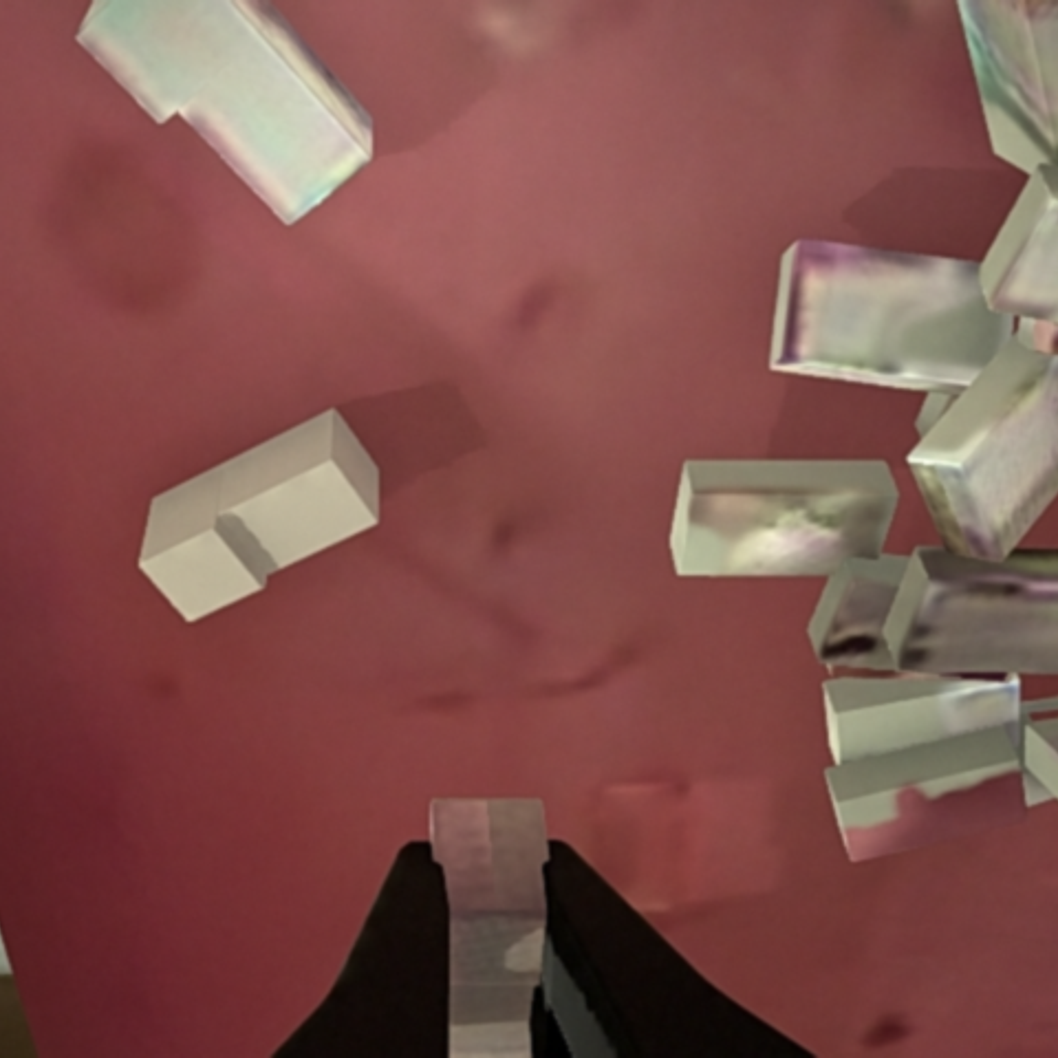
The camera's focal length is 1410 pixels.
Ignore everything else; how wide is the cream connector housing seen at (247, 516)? roughly 14 mm
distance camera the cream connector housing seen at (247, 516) roughly 147 mm
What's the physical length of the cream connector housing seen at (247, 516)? roughly 27 mm
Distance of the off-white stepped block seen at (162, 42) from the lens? roughly 117 mm
